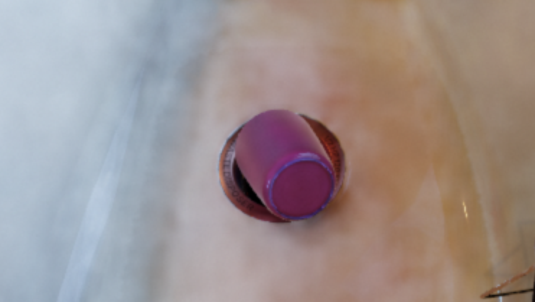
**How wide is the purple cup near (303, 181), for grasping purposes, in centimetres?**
Around 6.2 cm, I'd say.

